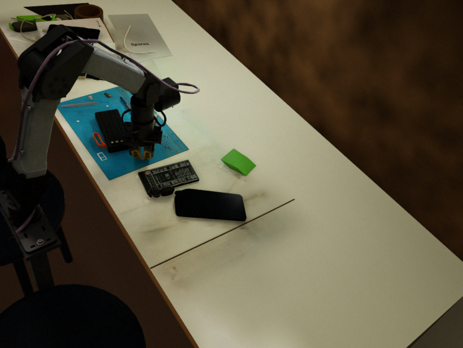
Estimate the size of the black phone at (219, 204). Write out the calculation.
Real span ≈ 17.9 cm
Opposite edges: (174, 201), (244, 207)
Span in pixels = sqrt((244 - 174)^2 + (207 - 201)^2) = 70 px
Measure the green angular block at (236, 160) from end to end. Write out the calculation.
Real span ≈ 8.3 cm
Opposite edges: (228, 153), (249, 172)
Span in pixels = sqrt((249 - 228)^2 + (172 - 153)^2) = 28 px
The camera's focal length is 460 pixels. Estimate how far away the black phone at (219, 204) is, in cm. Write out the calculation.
Depth = focal length * real span / span in pixels = 460 * 17.9 / 70 = 117.6 cm
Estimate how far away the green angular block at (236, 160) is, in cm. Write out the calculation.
Depth = focal length * real span / span in pixels = 460 * 8.3 / 28 = 136.4 cm
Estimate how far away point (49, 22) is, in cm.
156.6
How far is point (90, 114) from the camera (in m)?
1.352
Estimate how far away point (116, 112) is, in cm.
133.9
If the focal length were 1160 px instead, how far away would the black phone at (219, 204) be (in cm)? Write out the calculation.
Depth = focal length * real span / span in pixels = 1160 * 17.9 / 70 = 296.6 cm
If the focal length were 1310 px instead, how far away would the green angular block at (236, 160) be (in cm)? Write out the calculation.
Depth = focal length * real span / span in pixels = 1310 * 8.3 / 28 = 388.3 cm
